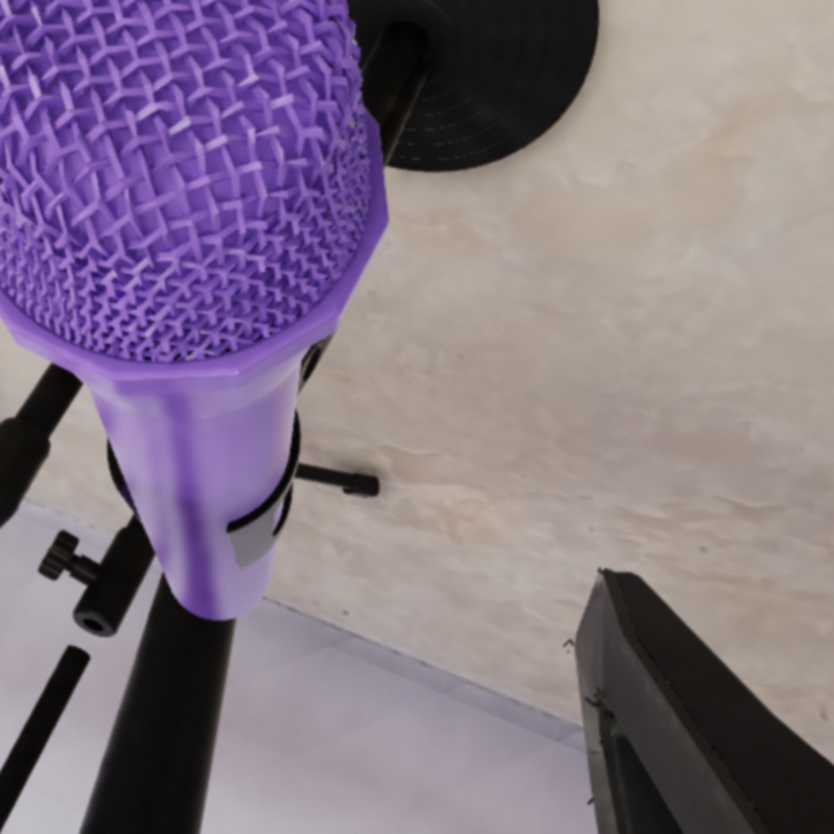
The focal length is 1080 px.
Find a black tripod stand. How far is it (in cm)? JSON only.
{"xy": [129, 549], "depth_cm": 41.8}
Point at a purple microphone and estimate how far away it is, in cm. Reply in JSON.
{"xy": [153, 49], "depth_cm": 9.8}
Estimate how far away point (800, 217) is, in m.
0.35
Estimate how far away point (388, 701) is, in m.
0.69
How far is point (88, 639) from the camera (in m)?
0.69
